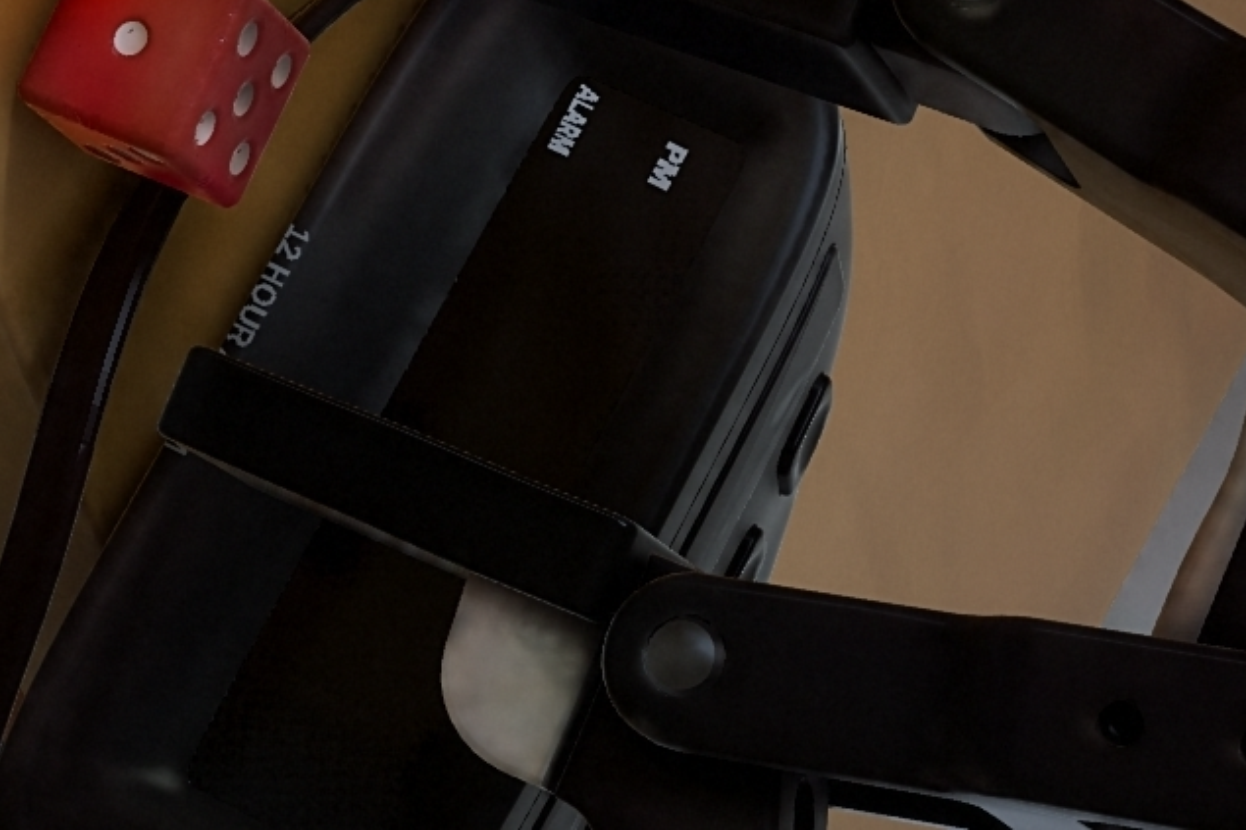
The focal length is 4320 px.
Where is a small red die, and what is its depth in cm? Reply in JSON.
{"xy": [167, 87], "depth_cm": 32.9}
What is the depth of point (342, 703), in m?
0.364
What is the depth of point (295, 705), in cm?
36.5
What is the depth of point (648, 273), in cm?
37.6
